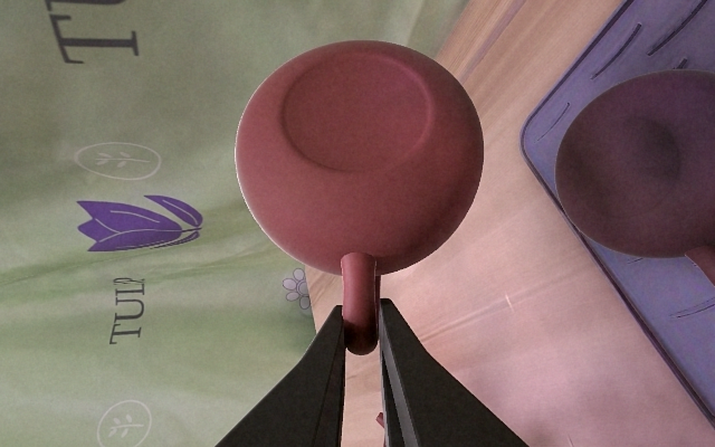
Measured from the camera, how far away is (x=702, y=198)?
0.132 metres

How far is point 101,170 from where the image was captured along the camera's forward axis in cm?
37.9

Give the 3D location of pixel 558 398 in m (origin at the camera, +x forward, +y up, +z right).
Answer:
(0.251, -0.120, 0.137)

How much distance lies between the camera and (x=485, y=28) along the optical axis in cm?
29.8

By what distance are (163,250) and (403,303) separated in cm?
38.5

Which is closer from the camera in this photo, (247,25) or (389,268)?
(389,268)

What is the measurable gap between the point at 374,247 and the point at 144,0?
0.254 metres

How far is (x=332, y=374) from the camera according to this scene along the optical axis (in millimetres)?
76

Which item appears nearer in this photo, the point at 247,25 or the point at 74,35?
the point at 74,35

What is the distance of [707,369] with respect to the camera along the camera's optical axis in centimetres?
17.3

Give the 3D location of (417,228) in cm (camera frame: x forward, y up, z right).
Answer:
(9.8, -0.1, 1.6)

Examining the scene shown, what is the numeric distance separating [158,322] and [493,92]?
68.1 centimetres

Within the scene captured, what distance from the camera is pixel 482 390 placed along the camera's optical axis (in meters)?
0.318

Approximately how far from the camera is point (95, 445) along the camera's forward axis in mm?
553

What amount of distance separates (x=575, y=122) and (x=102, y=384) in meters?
0.730

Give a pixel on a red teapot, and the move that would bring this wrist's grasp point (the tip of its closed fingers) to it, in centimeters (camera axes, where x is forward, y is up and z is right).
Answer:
[355,129], offset (-1.2, 5.5, -0.2)

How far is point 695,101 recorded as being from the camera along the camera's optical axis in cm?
13.3

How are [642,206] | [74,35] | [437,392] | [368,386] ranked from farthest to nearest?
1. [368,386]
2. [74,35]
3. [642,206]
4. [437,392]
